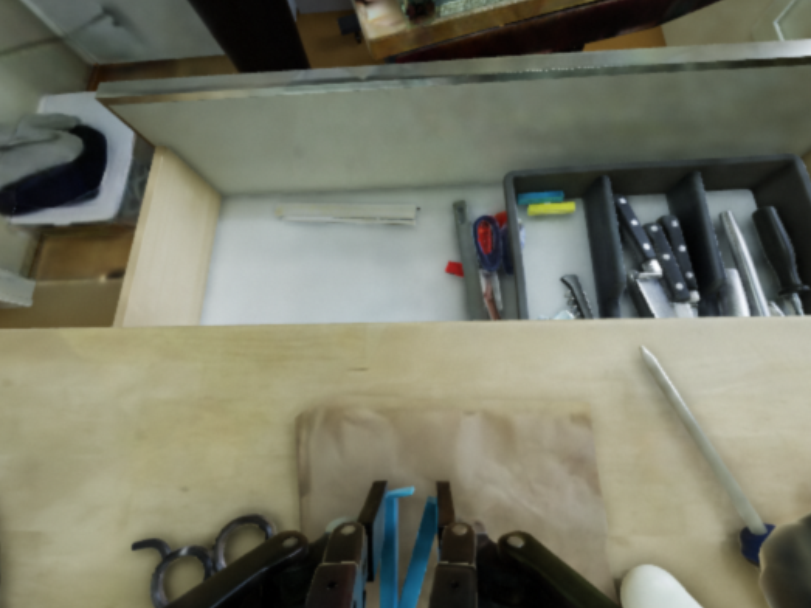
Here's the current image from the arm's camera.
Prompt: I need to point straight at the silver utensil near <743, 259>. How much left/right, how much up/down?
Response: right 36.3 cm / up 16.3 cm

